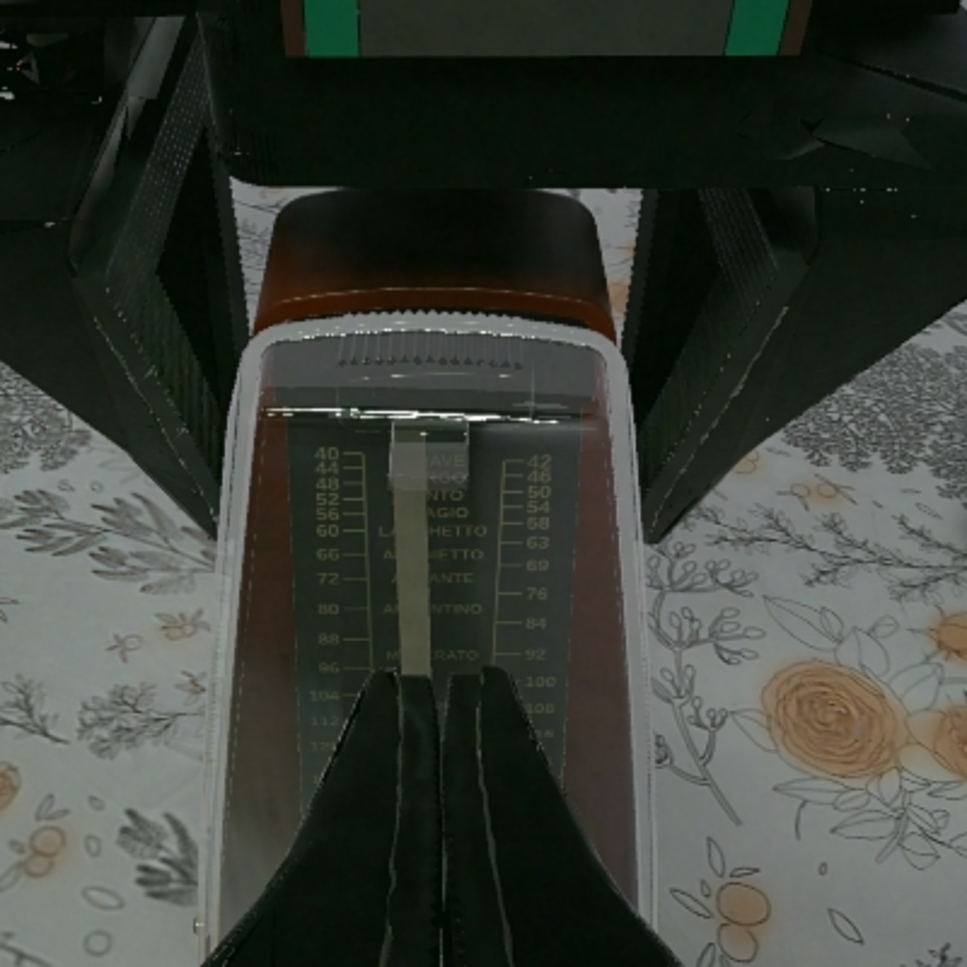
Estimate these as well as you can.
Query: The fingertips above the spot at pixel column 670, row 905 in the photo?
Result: Yes.
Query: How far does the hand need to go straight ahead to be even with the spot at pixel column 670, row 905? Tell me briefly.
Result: The spot at pixel column 670, row 905: 97 mm.
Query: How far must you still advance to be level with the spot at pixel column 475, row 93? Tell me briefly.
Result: 18 mm more.
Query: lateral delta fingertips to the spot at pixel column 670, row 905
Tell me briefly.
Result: Approximately 59 mm right.
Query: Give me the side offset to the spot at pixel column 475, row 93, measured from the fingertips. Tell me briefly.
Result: 2 mm right, more or less.
